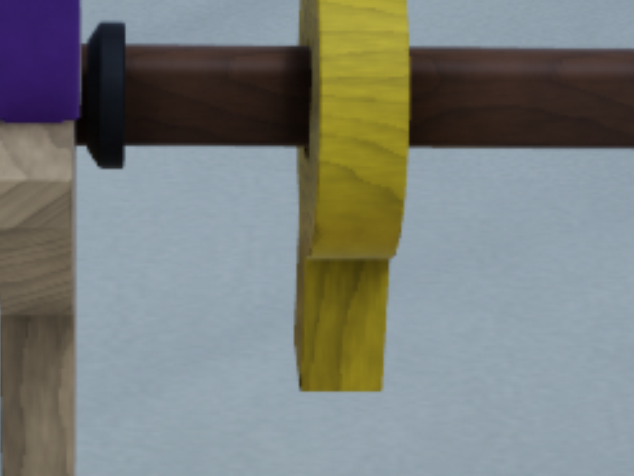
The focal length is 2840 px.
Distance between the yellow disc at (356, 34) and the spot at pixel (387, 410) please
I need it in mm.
277
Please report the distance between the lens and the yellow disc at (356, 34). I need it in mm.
442
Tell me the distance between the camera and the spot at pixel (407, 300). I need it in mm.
760
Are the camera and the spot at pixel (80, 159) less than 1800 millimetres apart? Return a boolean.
true
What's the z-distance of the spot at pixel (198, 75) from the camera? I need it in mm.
457
